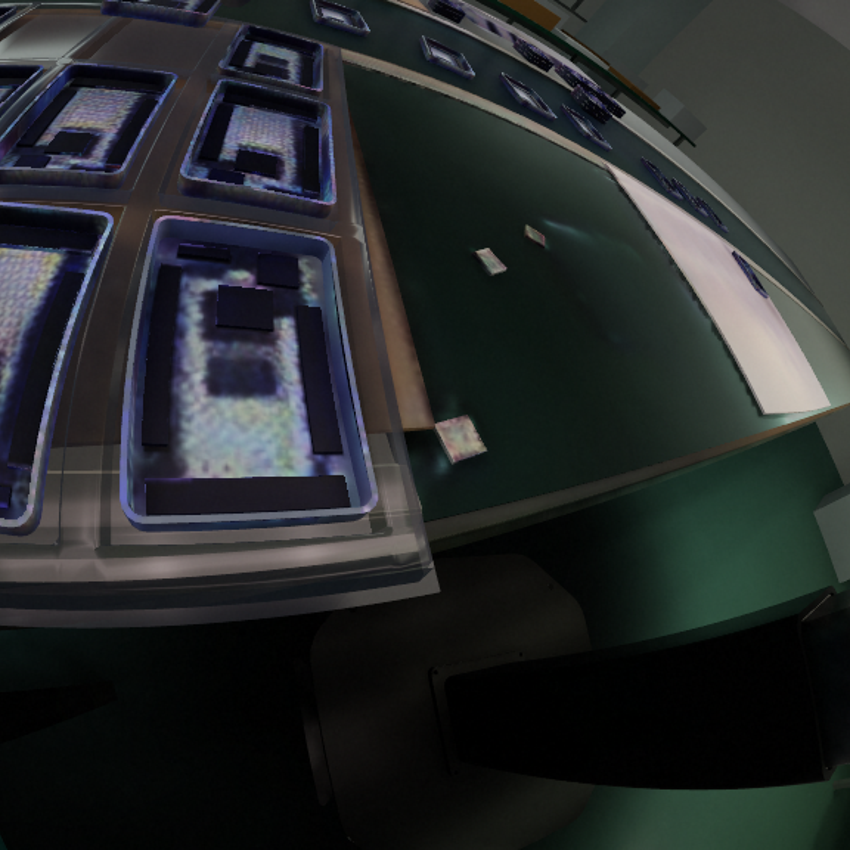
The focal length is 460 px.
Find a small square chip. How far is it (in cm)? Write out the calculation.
Location: (462, 433)
Edge pixels: (449, 419), (469, 457)
Span in the image = sqrt((469 - 449)**2 + (457 - 419)**2) = 43 px
Physical span ~ 1.7 cm
Depth = focal length * physical span / span in the image = 460 * 1.7 / 43 = 18.2 cm
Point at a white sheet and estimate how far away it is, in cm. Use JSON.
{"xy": [735, 322], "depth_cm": 50.0}
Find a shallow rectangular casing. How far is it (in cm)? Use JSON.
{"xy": [270, 64], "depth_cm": 20.8}
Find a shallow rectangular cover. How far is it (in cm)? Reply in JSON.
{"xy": [263, 363], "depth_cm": 12.3}
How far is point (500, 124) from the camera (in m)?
0.409
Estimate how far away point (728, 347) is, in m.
0.434
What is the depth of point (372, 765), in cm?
50.0
